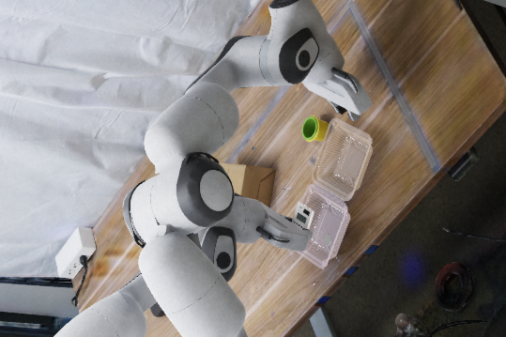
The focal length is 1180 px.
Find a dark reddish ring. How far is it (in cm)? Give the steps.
Pixel: (459, 269)
Edge pixels: (452, 261), (452, 311)
Apparent span = 311 − 261 = 50 px
Physical span ≈ 13.7 cm
Distance = focal length × physical span ÷ apparent span = 1180 × 13.7 ÷ 50 = 323.3 cm
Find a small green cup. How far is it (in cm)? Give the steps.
Pixel: (308, 130)
Edge pixels: (310, 116), (310, 139)
Apparent span = 139 − 116 = 23 px
Physical span ≈ 5.0 cm
Distance = focal length × physical span ÷ apparent span = 1180 × 5.0 ÷ 23 = 256.5 cm
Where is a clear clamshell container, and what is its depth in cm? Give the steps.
Pixel: (350, 159)
Edge pixels: (308, 259), (355, 127)
Apparent span = √((355 − 308)² + (259 − 127)²) = 140 px
Physical span ≈ 28.8 cm
Distance = focal length × physical span ÷ apparent span = 1180 × 28.8 ÷ 140 = 242.7 cm
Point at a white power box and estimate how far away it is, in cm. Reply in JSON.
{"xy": [68, 259], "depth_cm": 321.7}
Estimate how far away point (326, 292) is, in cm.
242.0
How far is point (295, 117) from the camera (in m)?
2.604
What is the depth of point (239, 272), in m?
2.662
